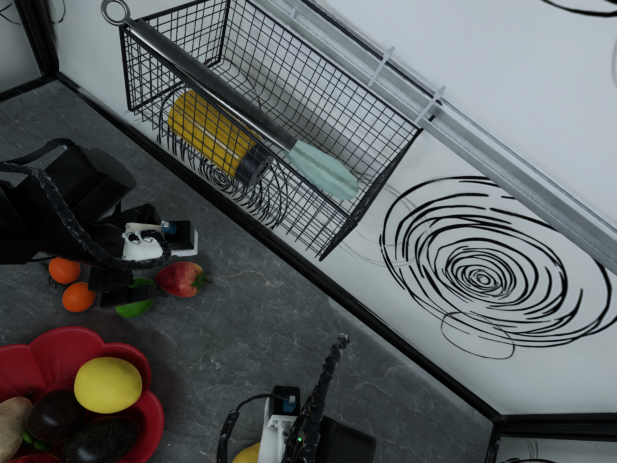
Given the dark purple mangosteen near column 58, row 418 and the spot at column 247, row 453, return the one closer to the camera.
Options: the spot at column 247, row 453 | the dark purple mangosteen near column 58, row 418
the dark purple mangosteen near column 58, row 418
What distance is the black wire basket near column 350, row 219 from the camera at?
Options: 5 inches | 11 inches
11 inches
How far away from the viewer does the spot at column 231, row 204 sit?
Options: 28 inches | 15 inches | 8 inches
28 inches
